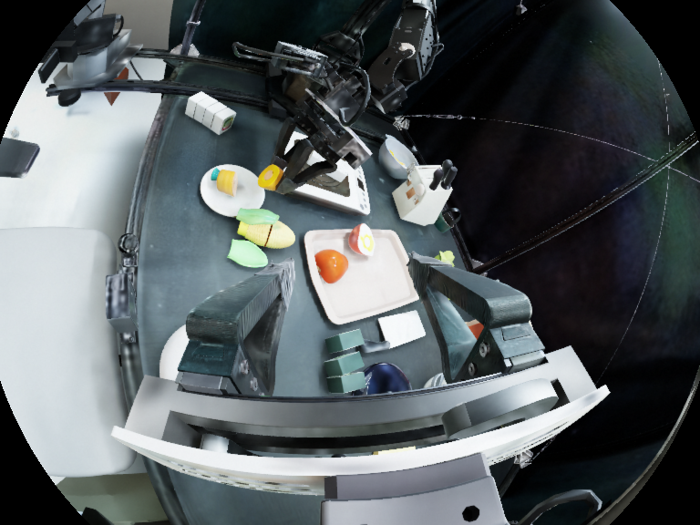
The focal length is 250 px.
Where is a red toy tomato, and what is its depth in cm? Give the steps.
Location: (337, 263)
Opposite edges: (318, 251), (342, 276)
Size in the image = √((342 - 318)² + (276 - 251)²) = 35 px
Physical size ≈ 5.1 cm
Distance = focal length · physical size / size in the image = 250 · 5.1 / 35 = 36.4 cm
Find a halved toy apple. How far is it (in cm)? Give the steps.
Location: (365, 239)
Opposite edges: (356, 227), (366, 255)
Size in the image = √((366 - 356)² + (255 - 227)²) = 30 px
Physical size ≈ 5.0 cm
Distance = focal length · physical size / size in the image = 250 · 5.0 / 30 = 41.7 cm
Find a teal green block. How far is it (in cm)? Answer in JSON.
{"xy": [336, 383], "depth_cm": 29.0}
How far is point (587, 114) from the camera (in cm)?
35.3
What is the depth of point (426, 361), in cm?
42.7
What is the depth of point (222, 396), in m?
0.061
